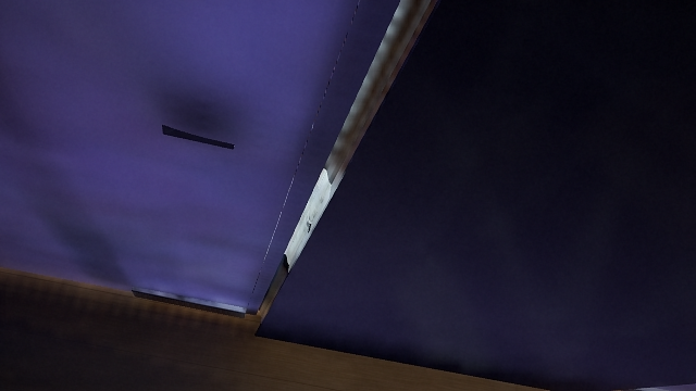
- Camera-to-pixel x=313, y=79 range? Use cm.
- 58.3 centimeters
- Work out how far pixel x=94, y=361 is from the camera's viewpoint. Use cm.
- 170.0 centimeters
- From the camera, how far is pixel x=603, y=253? Use cm.
- 73.6 centimeters
